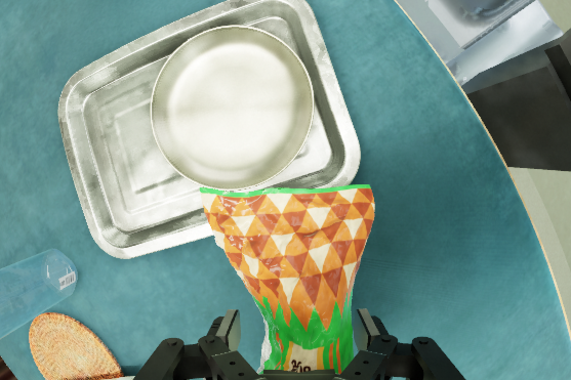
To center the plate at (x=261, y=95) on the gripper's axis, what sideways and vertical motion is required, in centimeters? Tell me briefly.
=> It's 2.8 centimeters left and 15.6 centimeters up.
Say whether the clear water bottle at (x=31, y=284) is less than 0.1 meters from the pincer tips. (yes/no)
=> no
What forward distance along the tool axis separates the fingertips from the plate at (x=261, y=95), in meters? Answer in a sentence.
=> Counting only the direction the gripper points, the plate at (x=261, y=95) is ahead of the jaw tips by 0.079 meters.
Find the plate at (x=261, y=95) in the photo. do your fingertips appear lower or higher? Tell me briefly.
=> In the photo, the fingertips appear lower than the plate at (x=261, y=95).
